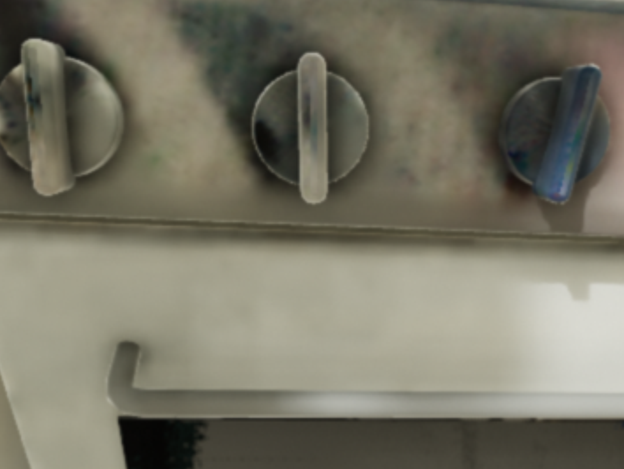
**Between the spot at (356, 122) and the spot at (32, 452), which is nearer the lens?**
The spot at (356, 122)

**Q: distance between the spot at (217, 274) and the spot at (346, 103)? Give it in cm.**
10.6cm

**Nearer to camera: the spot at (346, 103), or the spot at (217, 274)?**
The spot at (346, 103)

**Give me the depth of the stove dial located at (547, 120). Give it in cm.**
23.3cm

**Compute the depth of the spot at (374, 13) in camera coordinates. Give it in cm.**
23.1cm

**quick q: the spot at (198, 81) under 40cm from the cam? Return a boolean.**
True

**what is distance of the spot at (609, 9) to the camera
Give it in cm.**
23.6cm

